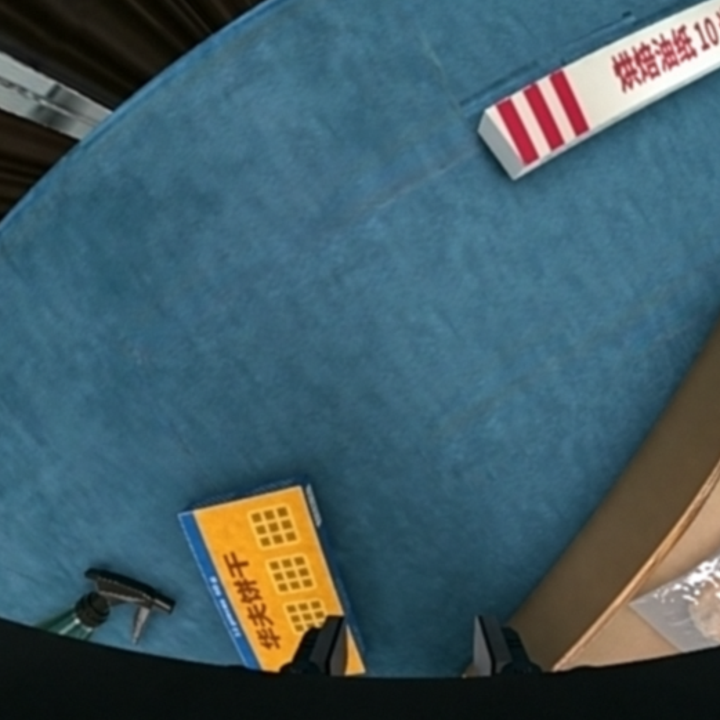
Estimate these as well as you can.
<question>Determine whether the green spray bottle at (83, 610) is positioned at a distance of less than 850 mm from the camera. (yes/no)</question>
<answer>yes</answer>
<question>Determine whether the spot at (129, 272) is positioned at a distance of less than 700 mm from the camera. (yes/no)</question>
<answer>yes</answer>
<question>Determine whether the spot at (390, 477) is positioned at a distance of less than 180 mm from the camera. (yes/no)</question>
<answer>no</answer>
